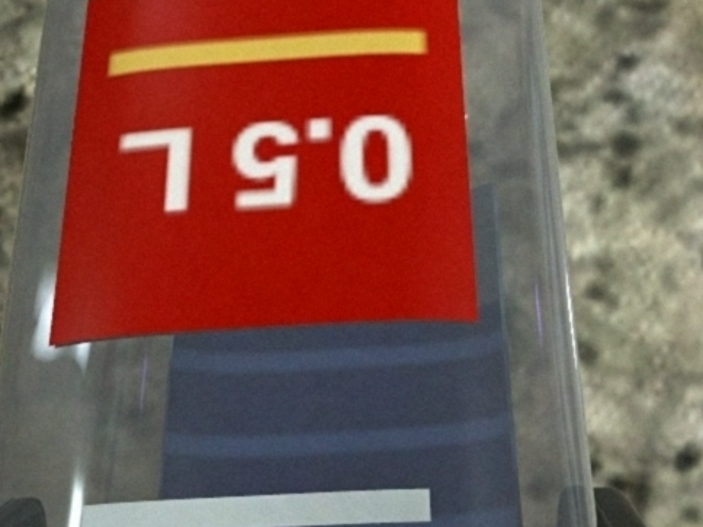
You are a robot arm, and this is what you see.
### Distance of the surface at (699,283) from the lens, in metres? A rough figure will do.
0.18 metres

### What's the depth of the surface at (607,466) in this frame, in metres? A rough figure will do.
0.17 metres

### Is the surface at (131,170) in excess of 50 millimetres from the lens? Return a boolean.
True

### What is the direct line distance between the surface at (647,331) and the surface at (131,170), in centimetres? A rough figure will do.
10 centimetres

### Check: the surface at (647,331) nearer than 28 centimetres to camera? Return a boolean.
True

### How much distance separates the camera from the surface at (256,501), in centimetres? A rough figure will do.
9 centimetres

